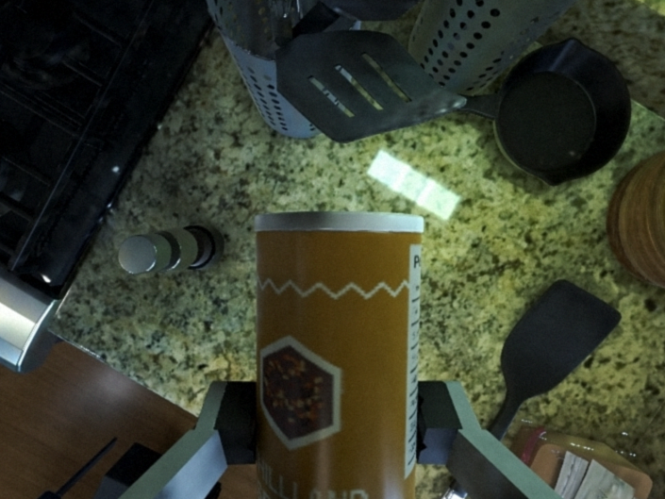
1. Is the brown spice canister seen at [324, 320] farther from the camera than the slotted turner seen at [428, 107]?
no
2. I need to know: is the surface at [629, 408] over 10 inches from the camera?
yes
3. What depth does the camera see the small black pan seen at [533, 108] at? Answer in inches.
16.6 inches
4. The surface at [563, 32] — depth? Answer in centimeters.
39.4 centimeters
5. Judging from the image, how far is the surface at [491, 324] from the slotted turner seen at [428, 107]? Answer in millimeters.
352 millimeters
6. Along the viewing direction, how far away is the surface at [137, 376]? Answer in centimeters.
42.0 centimeters
